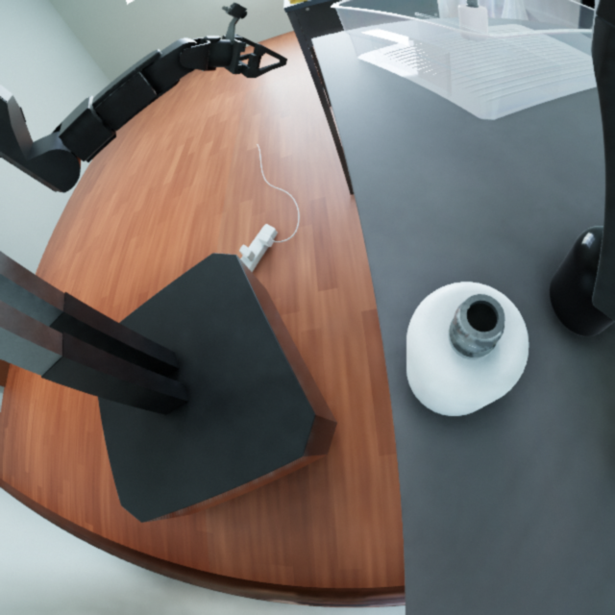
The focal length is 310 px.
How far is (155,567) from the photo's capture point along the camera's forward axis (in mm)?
655

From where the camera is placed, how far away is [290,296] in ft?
3.35

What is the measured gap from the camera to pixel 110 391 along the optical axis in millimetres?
508

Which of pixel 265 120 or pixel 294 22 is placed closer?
pixel 294 22

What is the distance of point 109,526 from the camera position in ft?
2.73

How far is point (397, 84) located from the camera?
0.620 feet

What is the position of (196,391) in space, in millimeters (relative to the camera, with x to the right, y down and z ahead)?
(-263, 199, 687)

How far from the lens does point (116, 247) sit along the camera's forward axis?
152.6 centimetres

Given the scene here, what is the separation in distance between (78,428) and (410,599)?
1544 millimetres

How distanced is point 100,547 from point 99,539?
0.302 ft

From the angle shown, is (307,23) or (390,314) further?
(307,23)

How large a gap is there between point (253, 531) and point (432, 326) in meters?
0.93

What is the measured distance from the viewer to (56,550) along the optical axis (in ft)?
1.84

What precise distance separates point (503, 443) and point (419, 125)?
17.5 cm

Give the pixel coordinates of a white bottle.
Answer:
(465,321)

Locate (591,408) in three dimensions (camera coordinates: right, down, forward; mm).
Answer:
(104, 37, 76)

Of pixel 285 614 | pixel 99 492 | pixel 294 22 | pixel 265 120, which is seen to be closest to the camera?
pixel 285 614

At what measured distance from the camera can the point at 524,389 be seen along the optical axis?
0.09 meters
